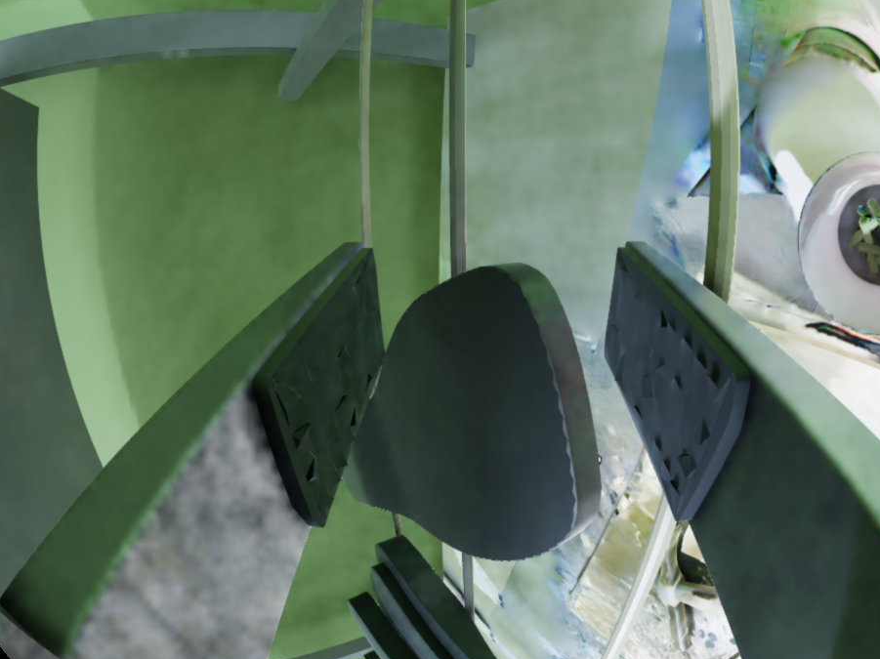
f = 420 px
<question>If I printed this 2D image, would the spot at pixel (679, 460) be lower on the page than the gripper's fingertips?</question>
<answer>yes</answer>
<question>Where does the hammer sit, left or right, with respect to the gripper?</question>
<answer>right</answer>
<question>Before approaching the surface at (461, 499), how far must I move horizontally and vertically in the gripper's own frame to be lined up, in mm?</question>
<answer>left by 10 mm; down by 80 mm</answer>
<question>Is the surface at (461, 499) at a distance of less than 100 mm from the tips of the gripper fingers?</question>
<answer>yes</answer>
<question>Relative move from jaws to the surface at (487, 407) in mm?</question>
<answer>left by 1 mm; down by 35 mm; forward by 12 mm</answer>
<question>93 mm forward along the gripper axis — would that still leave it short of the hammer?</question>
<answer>no</answer>
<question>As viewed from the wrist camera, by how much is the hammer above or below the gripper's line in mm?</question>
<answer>down by 327 mm</answer>
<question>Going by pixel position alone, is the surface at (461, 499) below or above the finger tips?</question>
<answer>below</answer>
